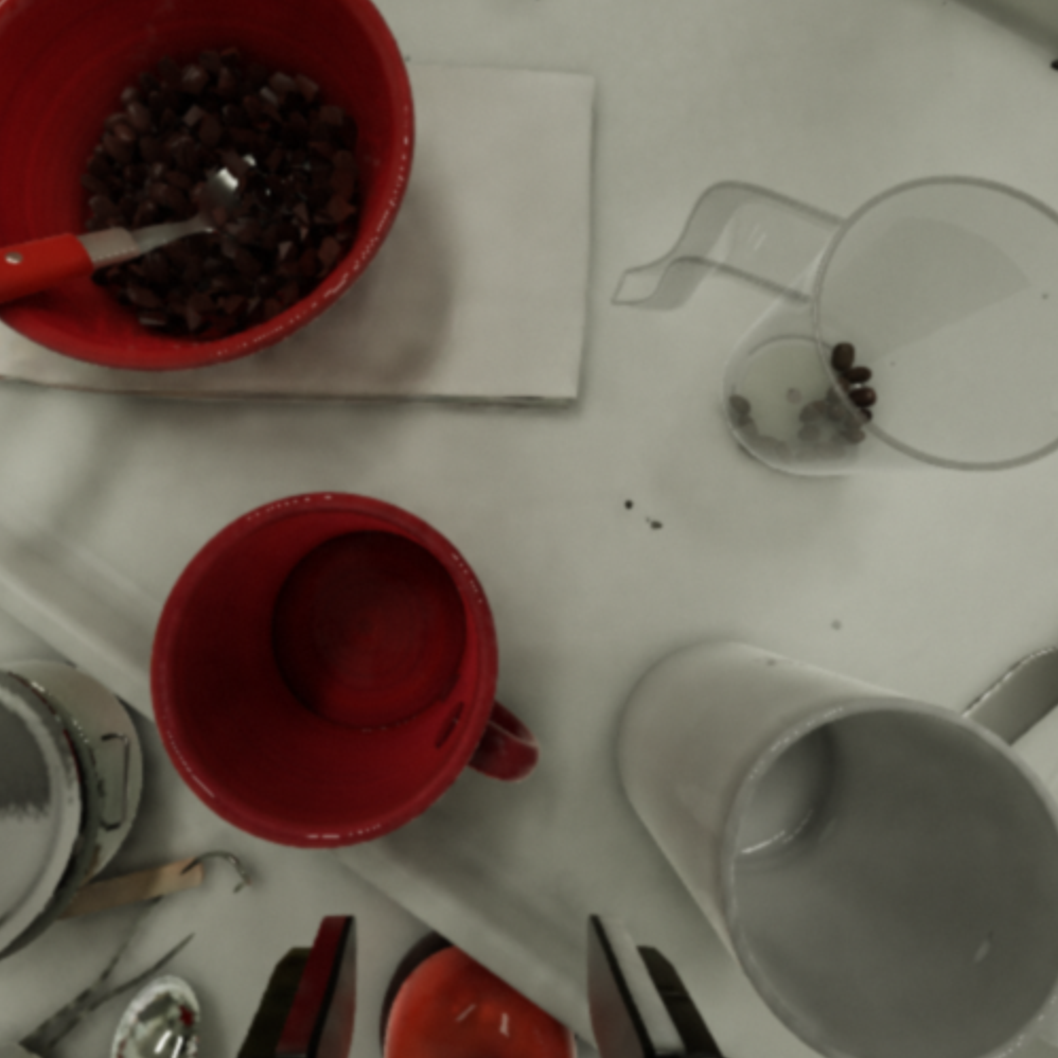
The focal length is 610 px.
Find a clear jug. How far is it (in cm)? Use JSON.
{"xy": [991, 346], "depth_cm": 19.7}
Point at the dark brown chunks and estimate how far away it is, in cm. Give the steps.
Pixel: (344, 191)
Edge pixels: (168, 311), (358, 192)
Size in pixels = √((358 - 168)² + (311 - 192)²) = 224 px
Physical size ≈ 8.7 cm
Depth = focal length · physical size / size in pixels = 610 · 8.7 / 224 = 23.7 cm
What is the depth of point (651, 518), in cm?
24.4
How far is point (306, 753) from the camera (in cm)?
20.1
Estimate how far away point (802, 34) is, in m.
0.269
